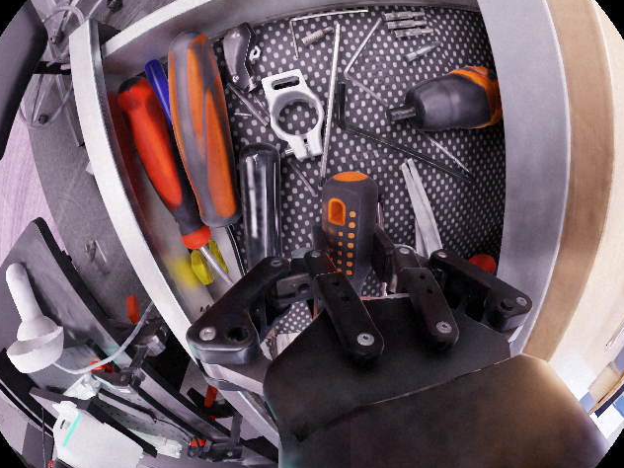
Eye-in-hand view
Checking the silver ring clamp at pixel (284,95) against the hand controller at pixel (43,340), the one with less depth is the silver ring clamp.
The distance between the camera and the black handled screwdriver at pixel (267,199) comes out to 13.7 centimetres.
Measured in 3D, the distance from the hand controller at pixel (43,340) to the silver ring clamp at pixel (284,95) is 42.7 centimetres.
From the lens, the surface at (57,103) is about 64.5 centimetres away.
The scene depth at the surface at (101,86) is 7.8 centimetres.
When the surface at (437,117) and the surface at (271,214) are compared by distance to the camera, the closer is the surface at (437,117).
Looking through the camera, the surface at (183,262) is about 16.3 centimetres away.
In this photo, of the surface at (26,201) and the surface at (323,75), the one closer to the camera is the surface at (323,75).
